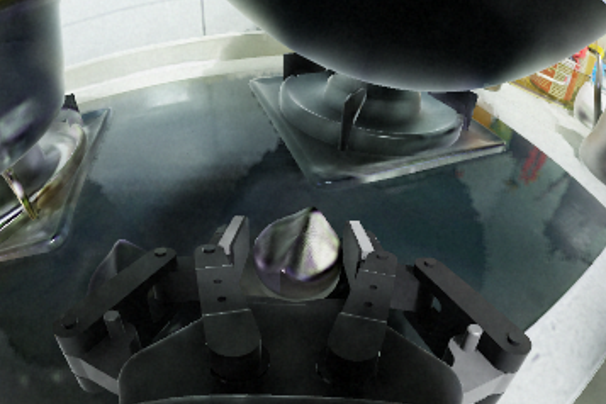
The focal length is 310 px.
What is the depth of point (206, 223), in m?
0.190
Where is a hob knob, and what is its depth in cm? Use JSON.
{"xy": [308, 255], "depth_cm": 14.4}
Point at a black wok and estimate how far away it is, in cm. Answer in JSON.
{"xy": [379, 19], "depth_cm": 13.2}
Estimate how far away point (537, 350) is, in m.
0.117
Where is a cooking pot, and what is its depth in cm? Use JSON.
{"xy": [5, 60], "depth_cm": 12.2}
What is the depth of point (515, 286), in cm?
14.8
